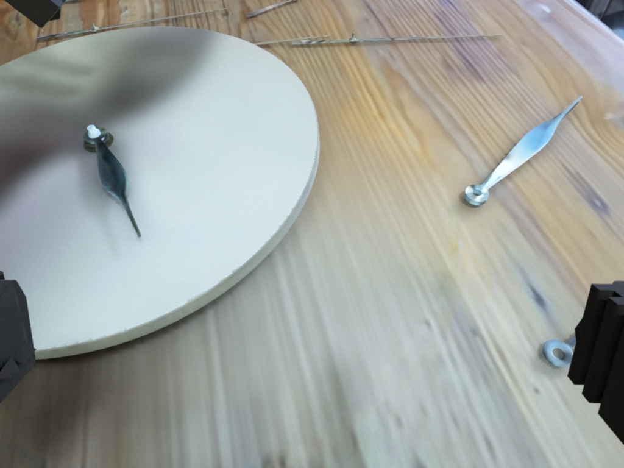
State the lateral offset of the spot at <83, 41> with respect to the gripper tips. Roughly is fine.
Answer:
It comes to 13 centimeters left.
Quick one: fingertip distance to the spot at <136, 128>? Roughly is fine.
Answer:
Roughly 18 centimeters.
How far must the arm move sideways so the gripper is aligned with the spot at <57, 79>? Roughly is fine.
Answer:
Best guess: 14 centimeters left.
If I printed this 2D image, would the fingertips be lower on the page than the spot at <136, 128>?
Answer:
Yes.
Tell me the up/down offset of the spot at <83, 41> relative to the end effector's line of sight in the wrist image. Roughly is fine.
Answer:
It's 5 centimeters up.
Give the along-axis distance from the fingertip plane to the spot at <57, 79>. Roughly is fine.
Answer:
About 20 centimeters, forward only.
